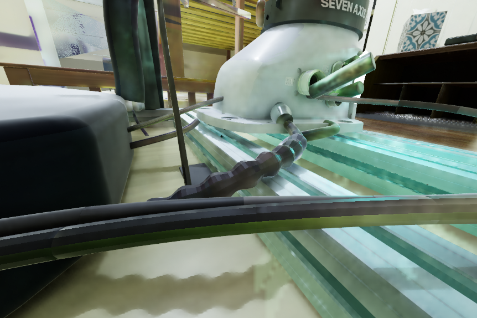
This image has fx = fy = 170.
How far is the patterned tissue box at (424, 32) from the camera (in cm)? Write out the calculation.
Actual size ≈ 15.8 cm
Edges: (403, 25), (438, 37)
Size in pixels = sqrt((438 - 403)^2 + (37 - 25)^2) = 37 px
Distance = focal length * actual size / size in pixels = 170 * 15.8 / 37 = 72.6 cm
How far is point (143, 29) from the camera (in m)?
0.326
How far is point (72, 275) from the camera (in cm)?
7.8
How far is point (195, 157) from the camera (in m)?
0.222
